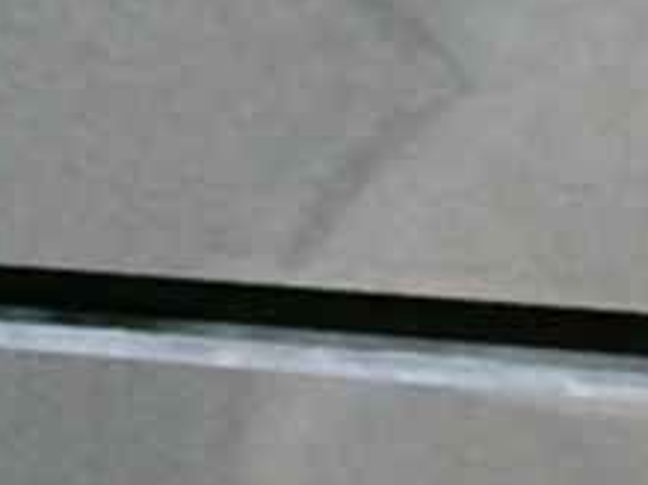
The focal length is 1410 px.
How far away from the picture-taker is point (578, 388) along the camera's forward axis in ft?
1.493

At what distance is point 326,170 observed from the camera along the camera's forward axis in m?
0.424

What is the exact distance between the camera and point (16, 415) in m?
0.523

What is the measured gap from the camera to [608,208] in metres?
0.408

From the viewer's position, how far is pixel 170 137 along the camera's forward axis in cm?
43.0

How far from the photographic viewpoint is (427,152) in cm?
41.1

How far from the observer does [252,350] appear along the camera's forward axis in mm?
484

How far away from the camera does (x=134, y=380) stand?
0.498 metres

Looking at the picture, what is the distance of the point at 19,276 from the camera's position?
54.1 centimetres
